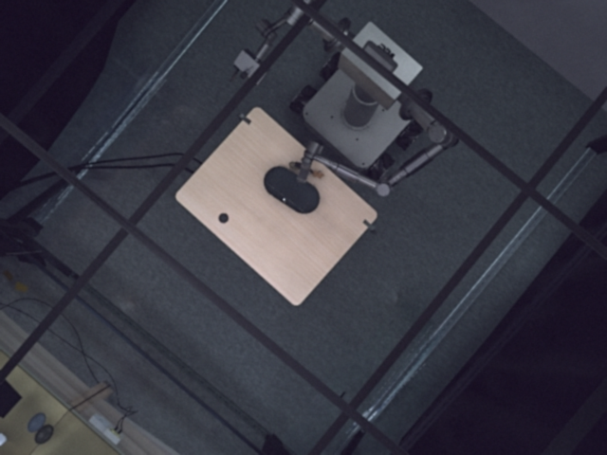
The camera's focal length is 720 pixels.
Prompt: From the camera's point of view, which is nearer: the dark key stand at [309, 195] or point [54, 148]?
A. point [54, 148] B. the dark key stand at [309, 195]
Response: B. the dark key stand at [309, 195]

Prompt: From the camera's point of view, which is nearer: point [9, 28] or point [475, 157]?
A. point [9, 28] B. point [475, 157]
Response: A. point [9, 28]

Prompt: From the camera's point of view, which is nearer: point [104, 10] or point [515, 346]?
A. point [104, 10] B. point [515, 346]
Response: A. point [104, 10]

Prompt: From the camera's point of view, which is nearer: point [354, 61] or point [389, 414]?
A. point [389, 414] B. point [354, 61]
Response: B. point [354, 61]

